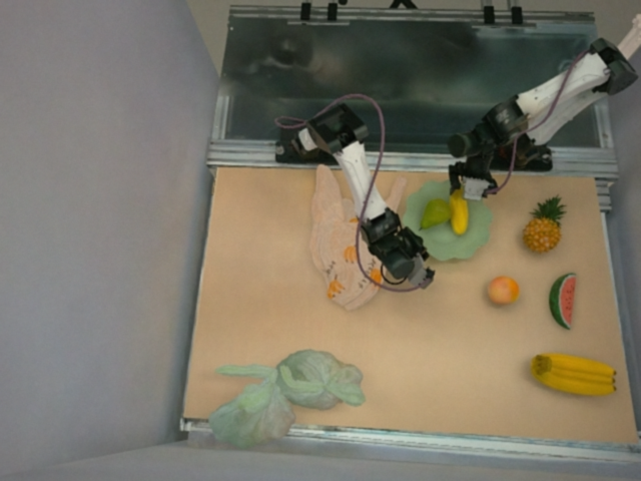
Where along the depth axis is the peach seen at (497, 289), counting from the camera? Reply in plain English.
1.18 meters.
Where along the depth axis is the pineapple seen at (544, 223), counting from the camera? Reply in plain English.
1.21 meters.
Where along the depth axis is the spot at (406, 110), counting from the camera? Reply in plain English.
1.42 meters.
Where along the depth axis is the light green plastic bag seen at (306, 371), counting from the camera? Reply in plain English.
1.08 meters.
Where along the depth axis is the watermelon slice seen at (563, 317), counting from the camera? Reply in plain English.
1.19 meters.
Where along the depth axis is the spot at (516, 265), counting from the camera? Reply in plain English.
1.26 meters.
